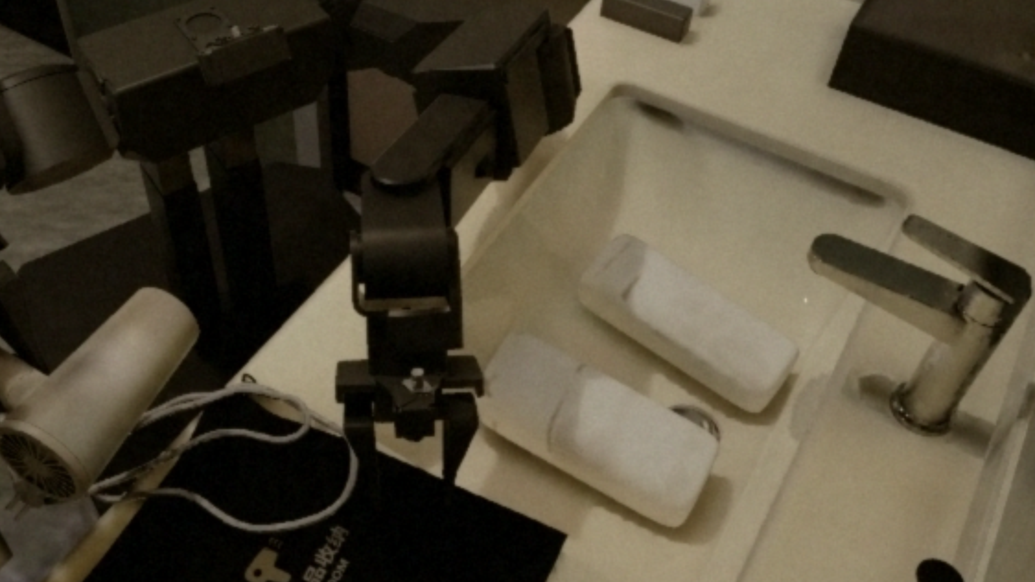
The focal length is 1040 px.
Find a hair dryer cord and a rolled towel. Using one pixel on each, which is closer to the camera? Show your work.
Hair dryer cord: pixel (150, 417), depth ≈ 83.2 cm
Rolled towel: pixel (523, 404), depth ≈ 94.5 cm
Depths: 83.2 < 94.5
Closer: hair dryer cord
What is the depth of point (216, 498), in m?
0.788
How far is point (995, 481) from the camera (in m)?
0.746
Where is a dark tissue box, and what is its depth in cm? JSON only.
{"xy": [918, 48], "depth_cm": 106.1}
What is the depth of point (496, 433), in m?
1.003
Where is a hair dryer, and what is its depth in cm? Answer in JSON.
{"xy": [43, 442], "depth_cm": 64.9}
